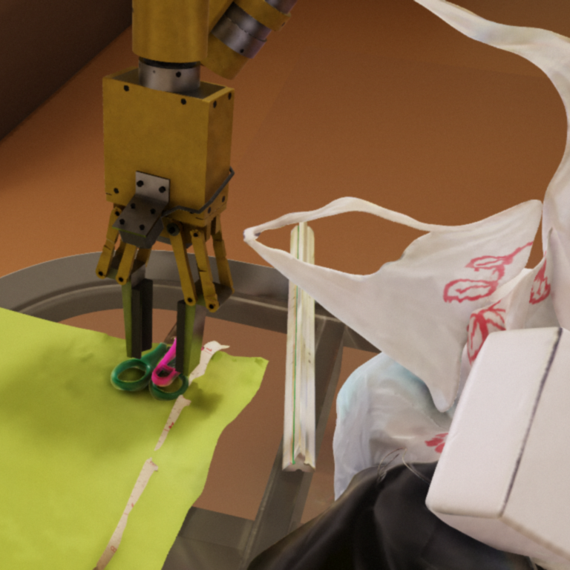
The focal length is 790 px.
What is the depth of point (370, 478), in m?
0.503
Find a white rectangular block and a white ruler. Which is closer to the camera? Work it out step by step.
White rectangular block: pixel (525, 395), depth ≈ 44.1 cm
White ruler: pixel (296, 444), depth ≈ 61.9 cm
Depths: 44.1 < 61.9
Closer to the camera: white rectangular block
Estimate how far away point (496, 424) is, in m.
0.445
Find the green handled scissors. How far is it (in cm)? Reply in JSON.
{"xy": [154, 357], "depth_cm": 69.8}
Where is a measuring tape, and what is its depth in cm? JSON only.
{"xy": [104, 561], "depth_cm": 54.3}
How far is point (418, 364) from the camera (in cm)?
56.0
